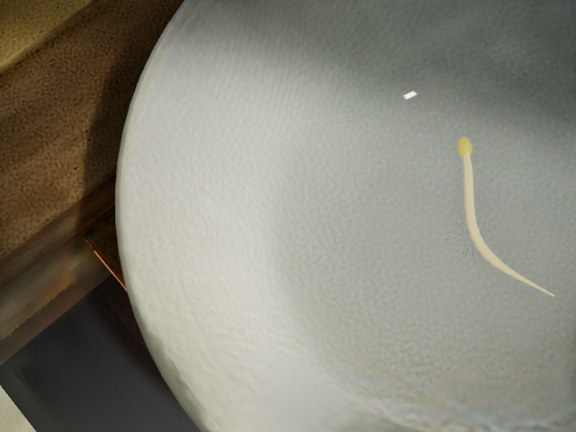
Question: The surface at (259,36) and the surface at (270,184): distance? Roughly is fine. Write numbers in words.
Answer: four centimetres

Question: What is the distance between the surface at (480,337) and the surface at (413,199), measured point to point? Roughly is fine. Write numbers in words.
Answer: four centimetres

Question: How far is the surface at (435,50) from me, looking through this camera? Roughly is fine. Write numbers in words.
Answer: twenty-eight centimetres

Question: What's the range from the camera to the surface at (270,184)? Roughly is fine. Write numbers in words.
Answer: twenty-seven centimetres

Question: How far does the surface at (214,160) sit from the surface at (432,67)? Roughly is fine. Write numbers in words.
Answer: seven centimetres

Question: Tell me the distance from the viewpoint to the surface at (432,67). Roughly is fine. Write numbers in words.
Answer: twenty-eight centimetres

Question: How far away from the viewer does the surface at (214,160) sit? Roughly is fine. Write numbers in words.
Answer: twenty-five centimetres

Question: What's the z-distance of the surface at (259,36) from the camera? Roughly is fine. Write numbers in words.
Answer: twenty-six centimetres

